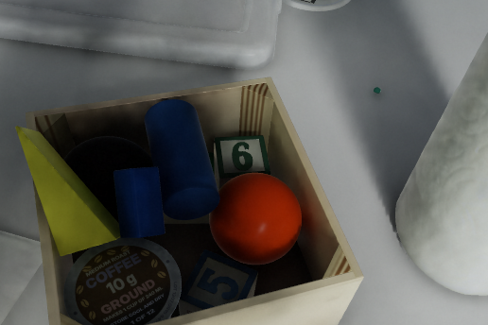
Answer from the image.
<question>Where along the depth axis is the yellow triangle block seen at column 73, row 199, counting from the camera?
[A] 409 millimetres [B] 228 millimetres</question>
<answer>[B]</answer>
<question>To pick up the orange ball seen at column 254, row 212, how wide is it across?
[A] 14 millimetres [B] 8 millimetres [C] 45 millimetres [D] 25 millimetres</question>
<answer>[C]</answer>
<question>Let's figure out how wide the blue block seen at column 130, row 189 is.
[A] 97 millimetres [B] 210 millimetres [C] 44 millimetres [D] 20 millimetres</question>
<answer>[D]</answer>
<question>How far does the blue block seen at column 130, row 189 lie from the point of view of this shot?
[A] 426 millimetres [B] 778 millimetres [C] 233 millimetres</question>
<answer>[C]</answer>
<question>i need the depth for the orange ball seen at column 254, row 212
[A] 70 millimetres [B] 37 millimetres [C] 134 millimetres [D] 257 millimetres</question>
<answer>[D]</answer>
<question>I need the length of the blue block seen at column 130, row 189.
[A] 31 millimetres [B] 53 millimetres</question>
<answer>[A]</answer>
